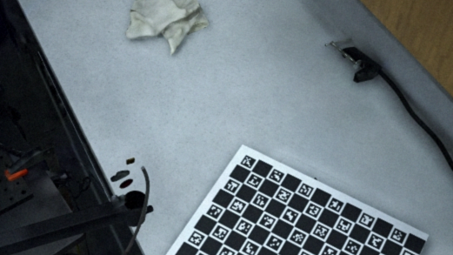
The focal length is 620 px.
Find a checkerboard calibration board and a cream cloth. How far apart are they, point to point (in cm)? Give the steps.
Checkerboard calibration board: at (229, 251), depth ~ 105.5 cm
Cream cloth: at (160, 8), depth ~ 137.4 cm
Difference in the image plane ~ 51.3 cm
Depth difference = 137.4 - 105.5 = 31.9 cm
Distance = sqrt(difference in the image plane**2 + depth difference**2) = sqrt(51.3**2 + 31.9**2) = 60.4 cm
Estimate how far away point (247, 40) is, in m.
1.38
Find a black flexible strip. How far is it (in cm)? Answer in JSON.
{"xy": [368, 69], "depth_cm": 131.0}
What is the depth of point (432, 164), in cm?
120.3
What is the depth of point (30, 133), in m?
2.27
